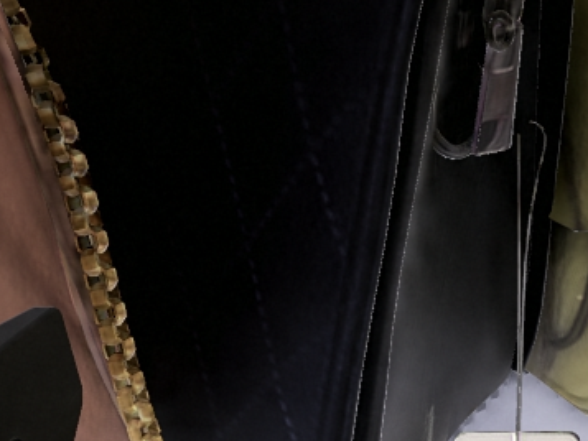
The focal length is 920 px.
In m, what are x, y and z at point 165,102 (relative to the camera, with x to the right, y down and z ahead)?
(-0.028, -0.026, 0.209)

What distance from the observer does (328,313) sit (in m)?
0.195

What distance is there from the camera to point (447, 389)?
0.249 metres

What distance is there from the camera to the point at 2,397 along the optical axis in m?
0.092

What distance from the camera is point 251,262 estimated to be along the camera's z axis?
20.5 cm

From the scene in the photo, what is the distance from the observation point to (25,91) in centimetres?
16.0

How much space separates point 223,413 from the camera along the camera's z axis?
9.00 inches

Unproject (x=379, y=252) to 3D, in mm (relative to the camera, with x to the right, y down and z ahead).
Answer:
(17, 6, 183)

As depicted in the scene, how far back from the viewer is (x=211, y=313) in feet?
0.722

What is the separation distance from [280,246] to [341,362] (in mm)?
28

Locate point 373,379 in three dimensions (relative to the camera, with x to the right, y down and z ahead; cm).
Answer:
(1.8, 3.5, 20.4)

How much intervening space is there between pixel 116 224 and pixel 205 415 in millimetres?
53

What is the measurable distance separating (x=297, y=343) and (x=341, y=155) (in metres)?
0.047

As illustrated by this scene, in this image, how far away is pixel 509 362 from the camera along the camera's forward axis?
27.4cm

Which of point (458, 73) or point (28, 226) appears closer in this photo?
point (28, 226)

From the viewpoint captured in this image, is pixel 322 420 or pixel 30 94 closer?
pixel 30 94

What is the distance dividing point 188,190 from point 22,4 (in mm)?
69

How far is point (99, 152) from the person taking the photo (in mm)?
234

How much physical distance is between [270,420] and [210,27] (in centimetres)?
9.0
